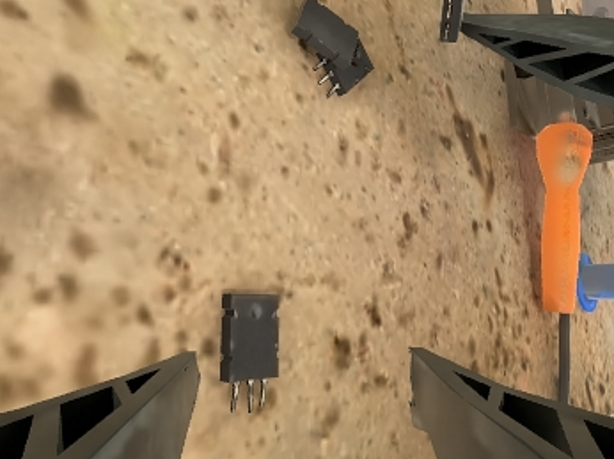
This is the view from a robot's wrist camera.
Operator: The black transistor at x=242, y=321 to the spot at x=192, y=362, how far?
1) 3.7 in 2) 5.5 in
Robot: 1
Operator: Depth check: is the black transistor at x=242, y=321 in front of the orange soldering iron at x=558, y=245 from the camera's point of view?
1) Yes 2) No
Robot: 1
Operator: How much distance separates the camera from the spot at x=187, y=358?
1) 1.4 in 2) 2.6 in
Robot: 2
Operator: How far from the spot at x=254, y=344 is the orange soldering iron at x=558, y=245?
1) 8.8 in 2) 15.6 in 3) 27.7 in
Robot: 1
Operator: Find the depth of the spot at x=510, y=117.
1) 4.8 in 2) 6.7 in 3) 9.4 in 4) 13.2 in
Robot: 4
Operator: Compute the norm of the vector from the spot at x=561, y=188 to the spot at x=582, y=266.
1) 3.8 in 2) 6.6 in 3) 11.5 in 4) 20.0 in
Robot: 1
Operator: Find the distance between the spot at x=563, y=59 and the camera.
1) 4.2 in 2) 6.5 in
Robot: 2
